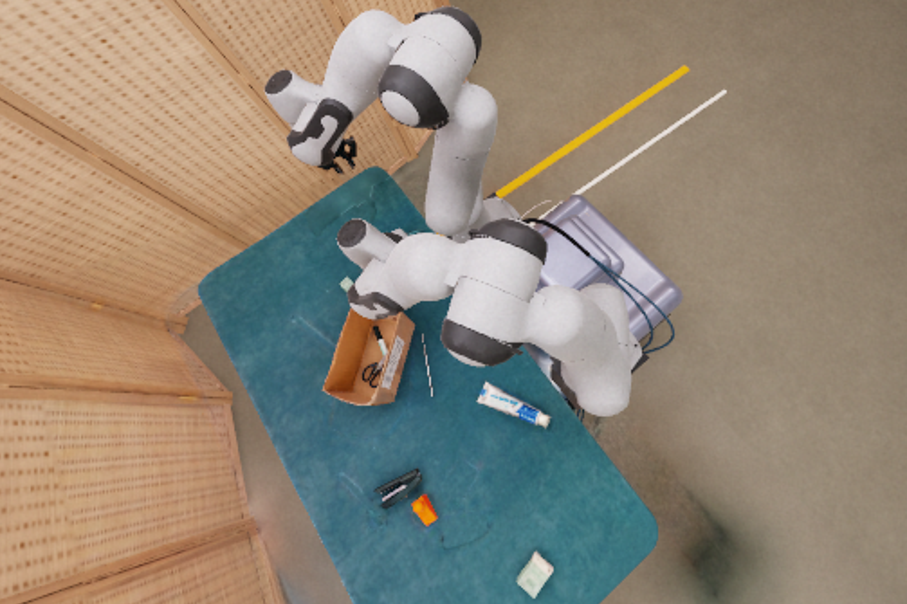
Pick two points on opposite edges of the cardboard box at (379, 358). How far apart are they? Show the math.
True span ≈ 18.0 cm
Endpoints: (337, 347), (403, 365)
Span in the image = √((403 - 337)² + (365 - 347)²) = 68 px
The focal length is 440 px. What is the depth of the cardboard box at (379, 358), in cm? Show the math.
Distance = focal length × true span / span in the image = 440 × 18.0 / 68 = 116.5 cm
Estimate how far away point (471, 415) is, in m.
1.185
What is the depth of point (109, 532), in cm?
126.0
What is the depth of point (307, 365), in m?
1.271
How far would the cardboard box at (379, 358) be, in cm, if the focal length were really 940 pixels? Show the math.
Distance = focal length × true span / span in the image = 940 × 18.0 / 68 = 248.8 cm
